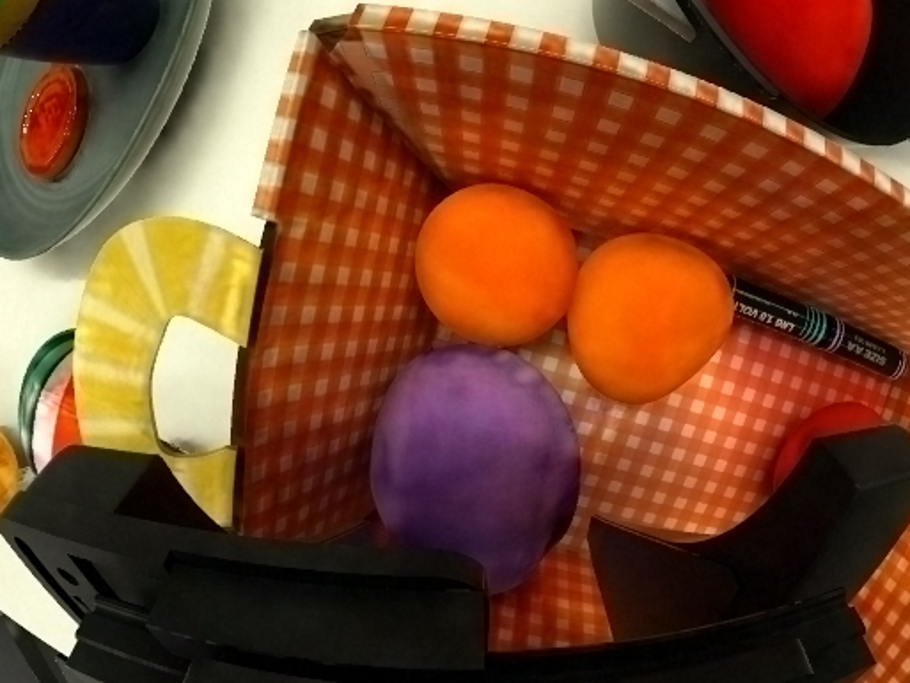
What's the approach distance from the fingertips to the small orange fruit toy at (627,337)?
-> 1.2 cm.
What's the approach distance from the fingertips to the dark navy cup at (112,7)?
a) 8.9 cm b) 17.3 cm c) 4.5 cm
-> a)
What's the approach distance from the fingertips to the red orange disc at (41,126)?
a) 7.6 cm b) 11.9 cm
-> b)
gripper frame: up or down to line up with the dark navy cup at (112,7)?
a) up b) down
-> a)
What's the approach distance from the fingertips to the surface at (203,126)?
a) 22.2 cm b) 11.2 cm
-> b)
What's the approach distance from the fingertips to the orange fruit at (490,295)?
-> 2.1 cm.
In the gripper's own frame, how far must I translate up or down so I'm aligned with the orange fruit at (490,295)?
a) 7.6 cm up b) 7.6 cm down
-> a)
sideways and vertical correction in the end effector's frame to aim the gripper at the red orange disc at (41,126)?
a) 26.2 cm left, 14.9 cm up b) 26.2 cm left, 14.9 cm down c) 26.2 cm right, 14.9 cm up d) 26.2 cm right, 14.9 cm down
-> a)
